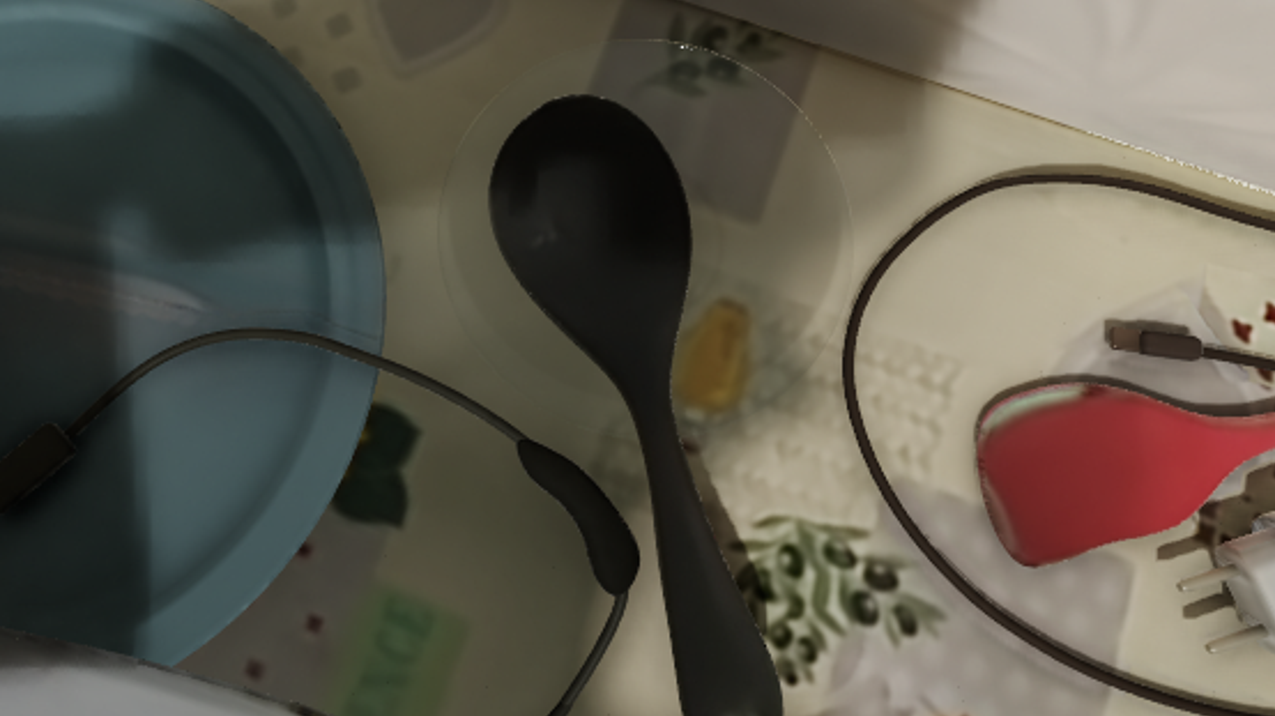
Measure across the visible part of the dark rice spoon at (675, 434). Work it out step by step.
Real span ≈ 20.9 cm
Edges: (545, 101), (784, 713)
Span in pixels = sqrt((784 - 545)^2 + (713 - 101)^2) = 657 px
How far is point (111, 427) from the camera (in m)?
0.308
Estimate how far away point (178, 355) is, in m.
0.314
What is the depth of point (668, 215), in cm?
31.6
